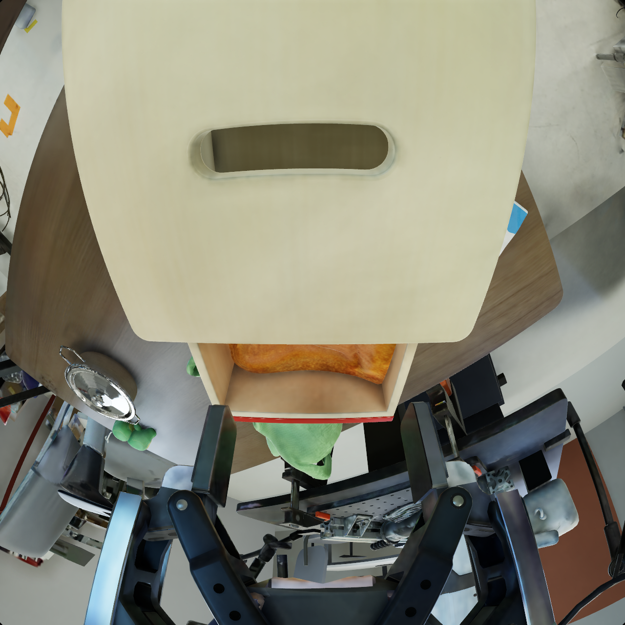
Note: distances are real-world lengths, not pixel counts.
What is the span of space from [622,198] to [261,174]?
1617 mm

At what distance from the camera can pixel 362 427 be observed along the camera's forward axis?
1.728m

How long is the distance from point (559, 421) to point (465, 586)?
381 mm

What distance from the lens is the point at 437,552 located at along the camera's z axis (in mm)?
63

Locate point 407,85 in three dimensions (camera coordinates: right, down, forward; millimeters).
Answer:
(26, -61, 63)

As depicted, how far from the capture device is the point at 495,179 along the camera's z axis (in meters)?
0.077

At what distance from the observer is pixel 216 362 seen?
169 mm

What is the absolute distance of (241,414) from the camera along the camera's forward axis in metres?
0.178

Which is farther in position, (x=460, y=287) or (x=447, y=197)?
(x=460, y=287)

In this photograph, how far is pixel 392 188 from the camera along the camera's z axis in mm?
82

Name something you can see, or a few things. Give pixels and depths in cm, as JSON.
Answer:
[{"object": "silver pot lid", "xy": [119, 409], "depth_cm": 30.5}, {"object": "green plush toy", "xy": [141, 441], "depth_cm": 36.9}]

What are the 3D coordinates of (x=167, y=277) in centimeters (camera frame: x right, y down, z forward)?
(-5.2, -1.3, 10.1)

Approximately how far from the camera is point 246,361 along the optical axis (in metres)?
0.185

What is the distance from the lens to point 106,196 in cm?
8.0

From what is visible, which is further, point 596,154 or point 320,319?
point 596,154

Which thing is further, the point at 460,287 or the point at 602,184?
the point at 602,184

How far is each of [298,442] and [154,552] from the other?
0.755ft

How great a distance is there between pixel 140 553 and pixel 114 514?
2.4 centimetres
